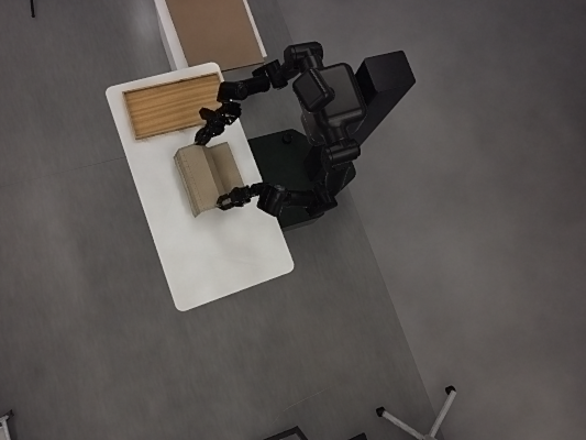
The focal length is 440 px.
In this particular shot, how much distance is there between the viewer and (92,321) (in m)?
2.675

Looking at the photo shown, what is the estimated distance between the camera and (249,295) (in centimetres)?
287.5

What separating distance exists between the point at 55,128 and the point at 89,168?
1.199 ft

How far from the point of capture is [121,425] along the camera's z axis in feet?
8.469

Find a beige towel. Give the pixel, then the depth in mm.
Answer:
(200,186), 2059 mm

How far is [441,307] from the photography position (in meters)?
3.087

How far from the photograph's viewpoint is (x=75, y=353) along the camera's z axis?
2619 mm

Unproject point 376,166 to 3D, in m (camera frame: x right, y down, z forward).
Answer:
(0.612, -0.391, 3.234)

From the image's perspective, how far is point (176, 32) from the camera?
2.687 meters

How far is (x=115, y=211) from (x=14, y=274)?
703mm

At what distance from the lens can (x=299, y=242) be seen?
3.011 metres

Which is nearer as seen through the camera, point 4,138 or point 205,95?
point 205,95

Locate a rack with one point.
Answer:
(4,431)

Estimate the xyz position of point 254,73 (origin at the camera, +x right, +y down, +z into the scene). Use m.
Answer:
(-0.185, -0.706, 2.106)

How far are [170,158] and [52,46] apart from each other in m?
1.625

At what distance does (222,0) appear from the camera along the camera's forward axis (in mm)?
2781

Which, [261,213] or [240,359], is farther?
[240,359]

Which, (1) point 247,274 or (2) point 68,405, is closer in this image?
(1) point 247,274

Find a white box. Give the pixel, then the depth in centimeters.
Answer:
(164, 12), 271.3 centimeters

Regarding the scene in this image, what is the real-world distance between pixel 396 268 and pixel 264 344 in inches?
41.46
